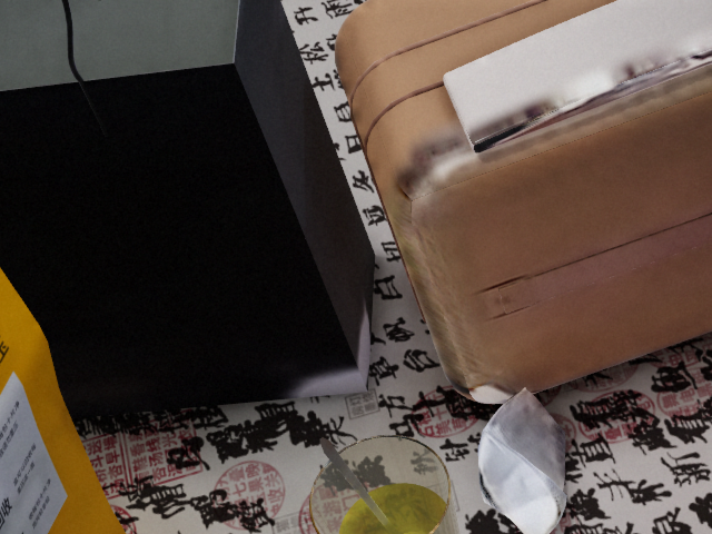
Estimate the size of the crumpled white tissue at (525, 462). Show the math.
True size ≈ 6.2 cm
Endpoints: (485, 427), (566, 497)
Size in the image = sqrt((566 - 485)^2 + (497 - 427)^2) = 107 px
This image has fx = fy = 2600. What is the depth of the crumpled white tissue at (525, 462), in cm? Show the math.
Distance from the camera = focal length * true size / size in the image = 2600 * 6.2 / 107 = 150.7 cm
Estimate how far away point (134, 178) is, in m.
1.41
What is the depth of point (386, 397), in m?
1.57
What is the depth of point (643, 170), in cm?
138.3
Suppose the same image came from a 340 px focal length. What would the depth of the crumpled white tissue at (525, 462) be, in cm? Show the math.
Distance from the camera = focal length * true size / size in the image = 340 * 6.2 / 107 = 19.7 cm
